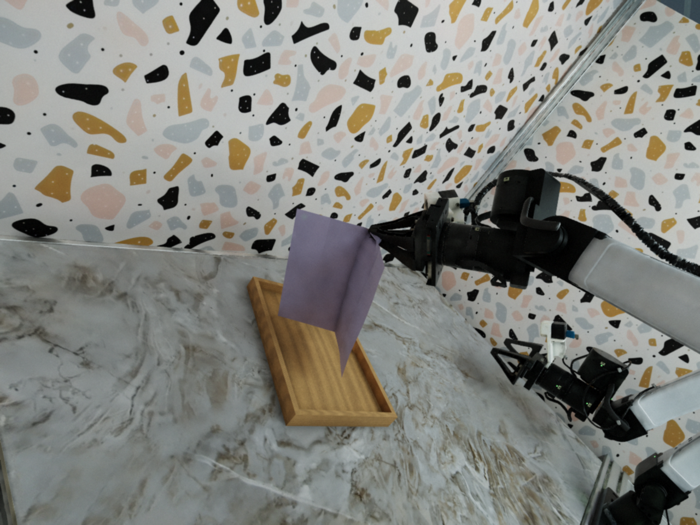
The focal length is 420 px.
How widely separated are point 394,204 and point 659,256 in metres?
0.740

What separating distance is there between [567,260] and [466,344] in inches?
28.33

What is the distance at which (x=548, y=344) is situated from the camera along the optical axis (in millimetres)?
848

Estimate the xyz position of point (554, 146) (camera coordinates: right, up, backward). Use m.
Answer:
(0.588, 0.334, -1.194)

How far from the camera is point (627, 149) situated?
110.0 centimetres

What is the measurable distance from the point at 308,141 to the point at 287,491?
0.555 metres

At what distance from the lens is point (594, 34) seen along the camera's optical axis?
110.4cm

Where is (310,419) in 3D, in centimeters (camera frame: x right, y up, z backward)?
(-5.2, -20.7, -54.8)

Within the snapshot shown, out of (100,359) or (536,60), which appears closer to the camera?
(100,359)

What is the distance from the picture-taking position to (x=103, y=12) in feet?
1.439

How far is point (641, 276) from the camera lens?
14.40 inches

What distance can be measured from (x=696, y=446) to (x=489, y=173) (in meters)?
0.818

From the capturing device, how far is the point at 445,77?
864 millimetres

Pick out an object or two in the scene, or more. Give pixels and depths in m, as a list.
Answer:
- wooden tray (283, 377): 0.569 m

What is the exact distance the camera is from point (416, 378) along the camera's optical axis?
816mm

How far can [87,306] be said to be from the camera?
0.502 metres

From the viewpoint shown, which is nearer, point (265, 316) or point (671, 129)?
point (265, 316)

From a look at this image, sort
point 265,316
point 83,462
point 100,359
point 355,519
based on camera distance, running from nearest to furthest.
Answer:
1. point 83,462
2. point 100,359
3. point 355,519
4. point 265,316
